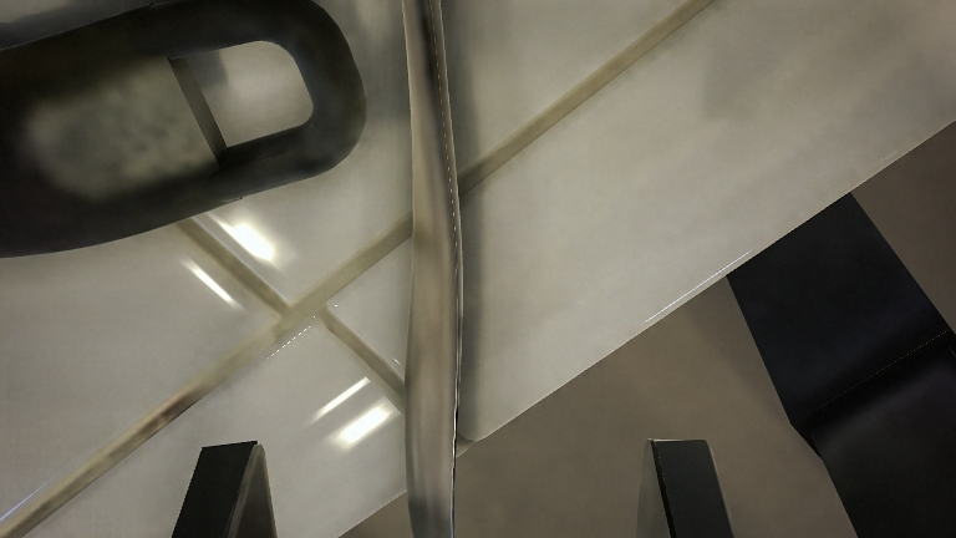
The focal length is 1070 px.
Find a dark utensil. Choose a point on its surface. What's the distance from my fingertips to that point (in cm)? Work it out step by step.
Where the fingertips would meet: at (457, 500), depth ≈ 12.2 cm
Dark utensil: at (138, 145), depth ≈ 13.2 cm
Ahead = object depth − fingertip depth = 13.2 − 12.2 = 1.0 cm
Right of the fingertips ≈ -3.9 cm
Down from the fingertips ≈ -4.2 cm
Distance = √(ahead² + right² + down²) = √(1.0² + (-3.9)² + (-4.2)²) = 5.8 cm
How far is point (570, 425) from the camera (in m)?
1.35
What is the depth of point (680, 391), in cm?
132.9
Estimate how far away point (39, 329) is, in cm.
17.3
